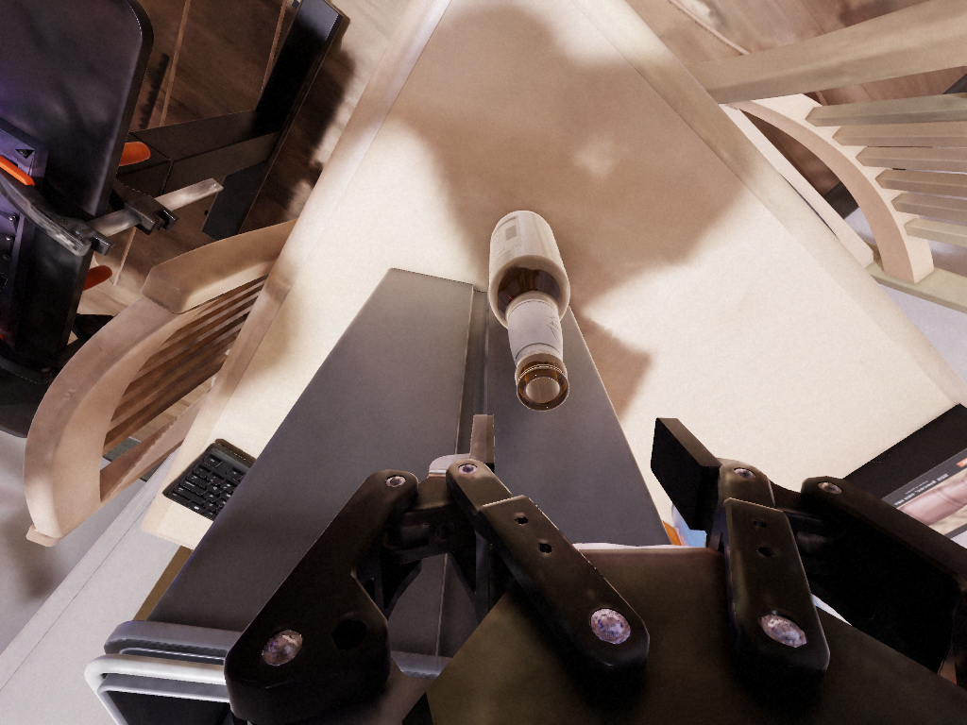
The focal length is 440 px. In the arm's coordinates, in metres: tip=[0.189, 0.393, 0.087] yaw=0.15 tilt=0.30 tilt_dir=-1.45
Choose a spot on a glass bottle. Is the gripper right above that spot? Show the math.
Glass bottle: at (514, 294)
Spot straight below the gripper: (540, 286)
Error right in the image ≈ -0.016 m
Error up in the image ≈ -0.005 m
Image right, in the arm's axes = (cos(yaw), sin(yaw)) = (cos(0.15), sin(0.15)) = (0.989, 0.149)
Image up, in the arm's axes = (-sin(yaw), cos(yaw)) = (-0.149, 0.989)
Move = error right * image right + error up * image up = -0.016 * (0.989, 0.149) + (-0.005) * (-0.149, 0.989) = (-0.015, -0.007) m
Target = tip + move = (0.189, 0.393) + (-0.015, -0.007) = (0.174, 0.386) m
Distance to move = sqrt((-0.015)^2 + (-0.007)^2) = 0.017 m
Lined up (within 0.02 m)? 0.017 < 0.02, so yes
